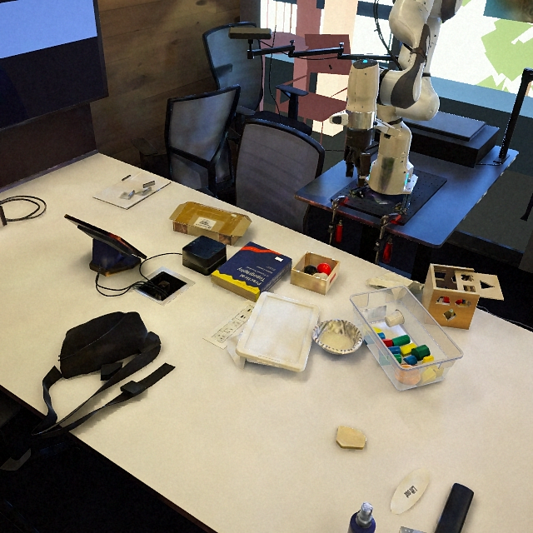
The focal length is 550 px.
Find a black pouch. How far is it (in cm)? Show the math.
Pixel: (85, 346)
Edge pixels: (43, 393), (156, 334)
Span in the image = √((156 − 43)² + (393 − 334)²) = 127 px
Physical span ≈ 35.3 cm
Distance = focal length × physical span ÷ span in the image = 550 × 35.3 ÷ 127 = 152.9 cm
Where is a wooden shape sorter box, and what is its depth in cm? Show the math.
Pixel: (431, 292)
Edge pixels: (458, 327), (466, 268)
Span in the image = √((466 − 458)² + (327 − 268)²) = 60 px
Physical span ≈ 19.6 cm
Distance = focal length × physical span ÷ span in the image = 550 × 19.6 ÷ 60 = 179.7 cm
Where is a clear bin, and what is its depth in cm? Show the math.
Pixel: (444, 347)
Edge pixels: (374, 289), (437, 381)
Span in the image = √((437 − 374)² + (381 − 289)²) = 112 px
Physical span ≈ 33.3 cm
Distance = focal length × physical span ÷ span in the image = 550 × 33.3 ÷ 112 = 163.5 cm
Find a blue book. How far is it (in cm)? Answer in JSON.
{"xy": [255, 259], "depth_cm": 195.0}
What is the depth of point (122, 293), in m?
1.83
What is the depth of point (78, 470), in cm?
213.0
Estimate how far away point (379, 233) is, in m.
2.10
